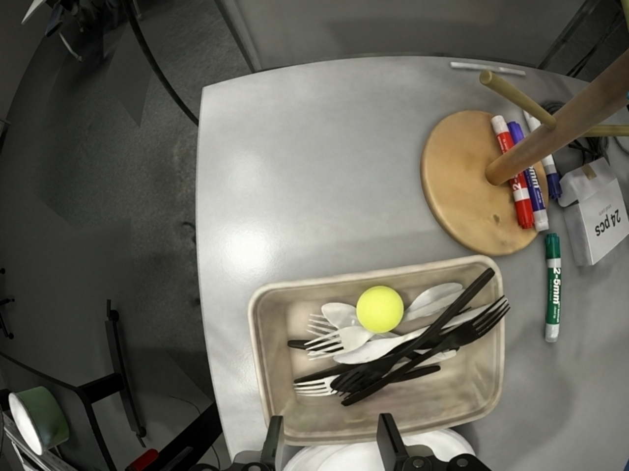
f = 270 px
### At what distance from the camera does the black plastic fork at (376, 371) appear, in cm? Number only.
22.1

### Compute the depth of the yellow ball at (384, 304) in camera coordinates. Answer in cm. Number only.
20.2

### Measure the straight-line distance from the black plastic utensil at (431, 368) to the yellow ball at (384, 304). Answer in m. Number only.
0.102

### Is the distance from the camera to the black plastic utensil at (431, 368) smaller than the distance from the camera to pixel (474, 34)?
yep

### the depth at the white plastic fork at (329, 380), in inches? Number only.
9.2

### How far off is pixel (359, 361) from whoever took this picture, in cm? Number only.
21.7

